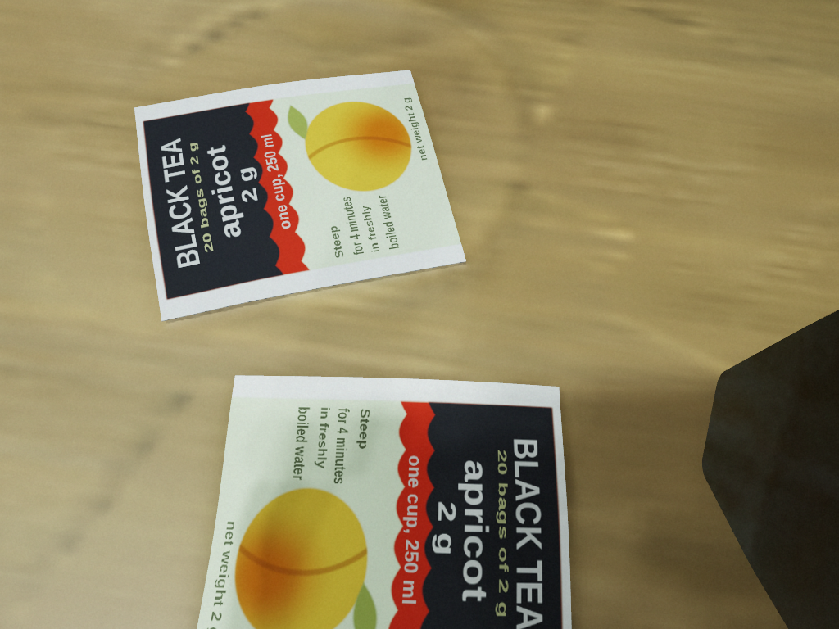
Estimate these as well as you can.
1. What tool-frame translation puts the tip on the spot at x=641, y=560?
right: 4.8 centimetres, down: 5.8 centimetres, forward: 4.1 centimetres
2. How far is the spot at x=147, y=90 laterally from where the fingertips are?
left: 5.7 centimetres
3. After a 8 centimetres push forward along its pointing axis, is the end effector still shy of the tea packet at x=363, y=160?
yes
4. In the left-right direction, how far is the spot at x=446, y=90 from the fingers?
right: 1.5 centimetres
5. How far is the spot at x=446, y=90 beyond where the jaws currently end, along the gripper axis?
13.0 centimetres
